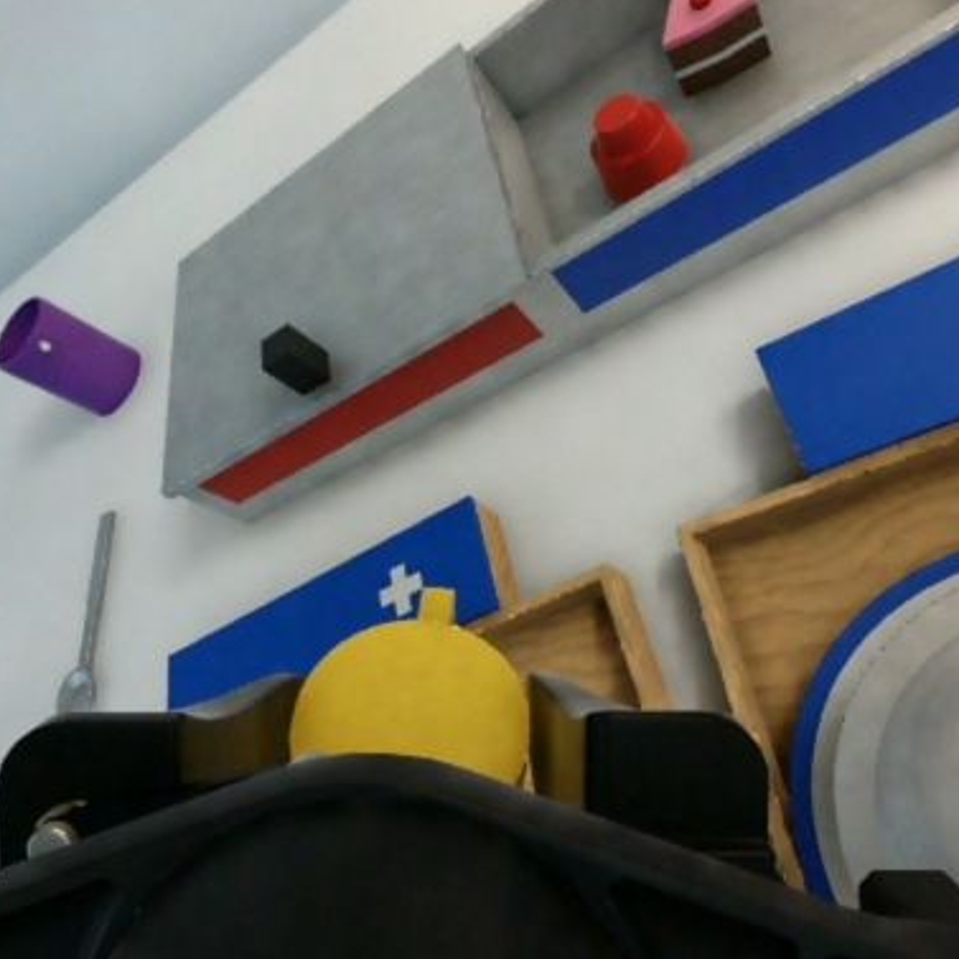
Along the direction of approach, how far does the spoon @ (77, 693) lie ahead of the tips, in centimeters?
20 centimeters
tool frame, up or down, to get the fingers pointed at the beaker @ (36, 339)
up
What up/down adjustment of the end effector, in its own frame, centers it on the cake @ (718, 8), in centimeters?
21 centimeters up
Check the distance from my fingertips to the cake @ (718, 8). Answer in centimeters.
26 centimeters
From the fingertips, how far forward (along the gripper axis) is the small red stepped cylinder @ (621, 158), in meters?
0.11 meters
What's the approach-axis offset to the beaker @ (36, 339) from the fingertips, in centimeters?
27 centimeters
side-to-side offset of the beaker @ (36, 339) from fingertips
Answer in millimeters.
231 millimeters left
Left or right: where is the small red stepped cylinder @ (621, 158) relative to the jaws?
right
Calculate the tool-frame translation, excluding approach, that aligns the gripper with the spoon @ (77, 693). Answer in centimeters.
18 centimeters left; 7 centimeters down
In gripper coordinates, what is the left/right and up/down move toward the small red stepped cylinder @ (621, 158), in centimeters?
7 centimeters right; 16 centimeters up
